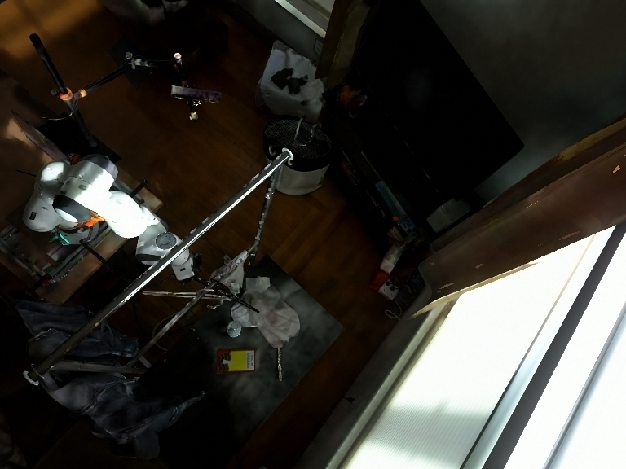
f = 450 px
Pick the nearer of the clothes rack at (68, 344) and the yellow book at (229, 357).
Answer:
the clothes rack
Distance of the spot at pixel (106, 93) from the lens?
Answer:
roughly 2.93m
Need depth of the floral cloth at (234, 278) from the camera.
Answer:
roughly 1.99m
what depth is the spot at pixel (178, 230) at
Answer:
roughly 2.75m
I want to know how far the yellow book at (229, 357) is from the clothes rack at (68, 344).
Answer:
roughly 1.22m
